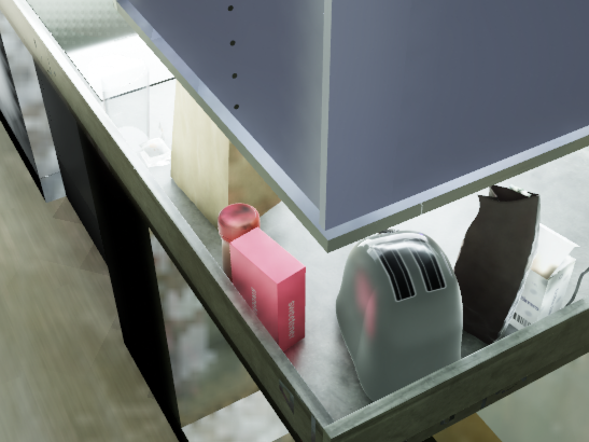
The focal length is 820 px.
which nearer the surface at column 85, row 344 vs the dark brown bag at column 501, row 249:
dark brown bag at column 501, row 249
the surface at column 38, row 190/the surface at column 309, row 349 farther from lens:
surface at column 38, row 190
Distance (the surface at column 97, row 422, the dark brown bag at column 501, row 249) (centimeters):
142
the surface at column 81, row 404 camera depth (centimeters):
230
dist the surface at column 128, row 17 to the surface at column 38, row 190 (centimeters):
191
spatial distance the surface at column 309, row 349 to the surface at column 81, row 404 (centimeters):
118
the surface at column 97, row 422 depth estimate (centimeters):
226
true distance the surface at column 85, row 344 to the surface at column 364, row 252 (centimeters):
144
